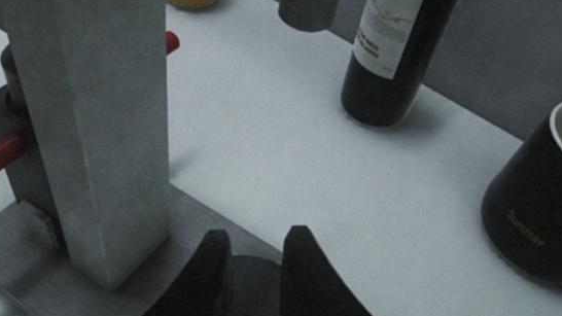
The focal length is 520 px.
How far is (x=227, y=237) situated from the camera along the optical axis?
112mm

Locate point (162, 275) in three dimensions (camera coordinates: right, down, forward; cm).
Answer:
(-6.8, 6.7, 30.2)

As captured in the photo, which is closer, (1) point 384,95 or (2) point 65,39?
(2) point 65,39

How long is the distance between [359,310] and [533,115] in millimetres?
404

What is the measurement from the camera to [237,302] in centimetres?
28.5

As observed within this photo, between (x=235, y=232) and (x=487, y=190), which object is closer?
(x=235, y=232)

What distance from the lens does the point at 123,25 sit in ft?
0.617

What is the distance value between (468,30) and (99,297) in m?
0.341

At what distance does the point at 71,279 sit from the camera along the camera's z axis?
11.54 inches

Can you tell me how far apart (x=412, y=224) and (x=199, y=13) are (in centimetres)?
28.9

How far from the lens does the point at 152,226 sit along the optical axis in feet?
0.963

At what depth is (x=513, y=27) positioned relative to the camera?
403 millimetres

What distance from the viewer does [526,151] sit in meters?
0.334

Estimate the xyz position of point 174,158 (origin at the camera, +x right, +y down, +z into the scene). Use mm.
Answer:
(-77, 0, 381)

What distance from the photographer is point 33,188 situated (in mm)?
273

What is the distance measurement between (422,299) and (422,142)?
0.144 m

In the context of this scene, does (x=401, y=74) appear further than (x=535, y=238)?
Yes
